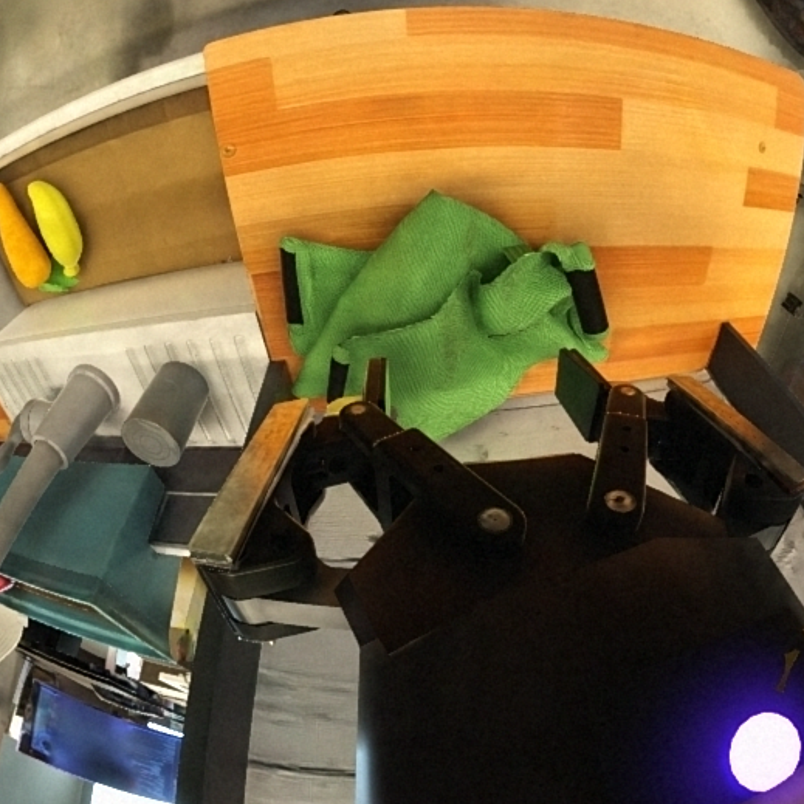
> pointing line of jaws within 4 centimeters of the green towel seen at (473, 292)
Yes
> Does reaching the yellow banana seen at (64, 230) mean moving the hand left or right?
left
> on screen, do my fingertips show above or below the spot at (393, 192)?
The fingertips appear below the spot at (393, 192) in the image.
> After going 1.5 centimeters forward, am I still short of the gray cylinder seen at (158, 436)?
Yes
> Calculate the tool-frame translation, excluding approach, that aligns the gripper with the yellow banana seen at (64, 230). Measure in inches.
To center the yellow banana seen at (64, 230) on the tool axis, the gripper moves 12.2 inches to the left and 2.4 inches up.
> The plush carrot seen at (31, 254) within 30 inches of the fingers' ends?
Yes
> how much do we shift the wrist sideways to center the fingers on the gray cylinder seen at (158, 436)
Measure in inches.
Should be 6.9 inches to the left.
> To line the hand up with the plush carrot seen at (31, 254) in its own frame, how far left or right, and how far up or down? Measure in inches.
Move 14.3 inches to the left and 1.8 inches up.
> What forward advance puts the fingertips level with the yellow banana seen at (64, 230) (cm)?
Looks like 13.4 centimeters.
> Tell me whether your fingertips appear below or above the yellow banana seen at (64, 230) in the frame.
In the frame, the fingertips are below the yellow banana seen at (64, 230).
